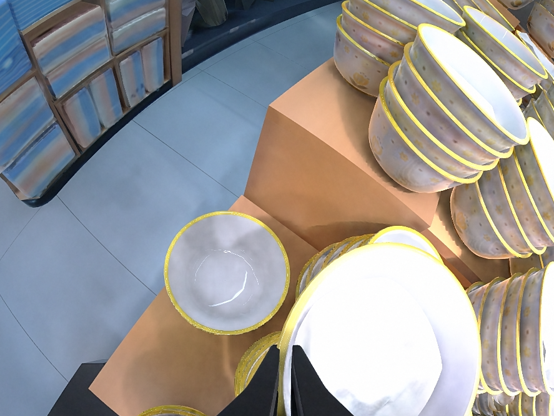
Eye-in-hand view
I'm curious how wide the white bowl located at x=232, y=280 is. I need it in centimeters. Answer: 12.0
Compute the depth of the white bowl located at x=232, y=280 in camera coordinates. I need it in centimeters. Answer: 30.6
